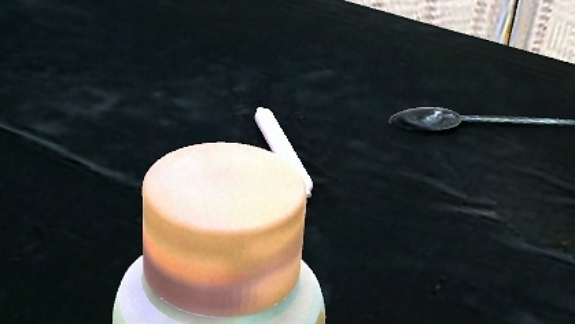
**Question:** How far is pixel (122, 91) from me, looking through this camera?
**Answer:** 24.8in

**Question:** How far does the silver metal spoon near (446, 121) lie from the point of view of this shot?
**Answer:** 24.0in

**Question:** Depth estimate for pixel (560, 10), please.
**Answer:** 42.3in

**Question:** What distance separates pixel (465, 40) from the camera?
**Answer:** 28.4in

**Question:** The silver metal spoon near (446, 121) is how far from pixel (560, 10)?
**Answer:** 20.8in

